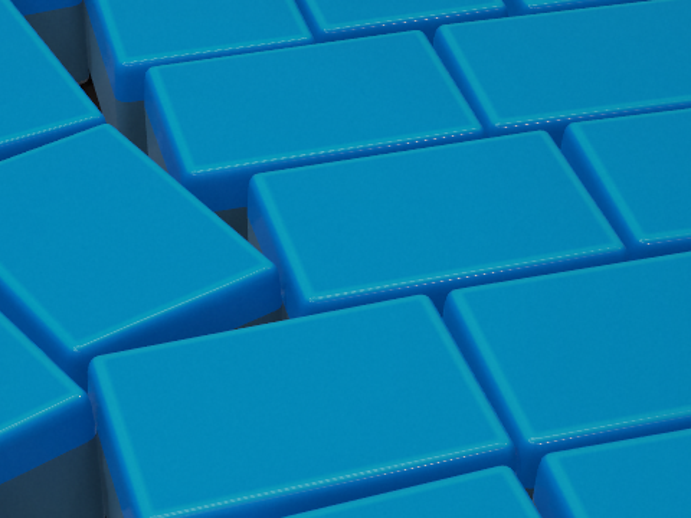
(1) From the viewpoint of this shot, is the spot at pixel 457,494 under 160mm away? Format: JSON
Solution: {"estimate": false}
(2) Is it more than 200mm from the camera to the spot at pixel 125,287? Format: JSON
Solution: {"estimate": true}
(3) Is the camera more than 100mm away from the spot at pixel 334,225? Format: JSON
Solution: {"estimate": true}
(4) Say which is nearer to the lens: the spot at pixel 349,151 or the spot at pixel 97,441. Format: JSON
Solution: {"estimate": "spot at pixel 97,441"}
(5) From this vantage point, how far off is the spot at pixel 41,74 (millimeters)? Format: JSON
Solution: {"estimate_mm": 323}
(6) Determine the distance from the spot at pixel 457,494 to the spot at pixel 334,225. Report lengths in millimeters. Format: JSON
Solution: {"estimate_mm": 61}
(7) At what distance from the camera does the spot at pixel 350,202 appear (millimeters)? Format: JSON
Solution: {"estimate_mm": 292}
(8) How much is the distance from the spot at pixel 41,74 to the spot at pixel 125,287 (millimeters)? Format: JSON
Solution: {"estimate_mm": 63}
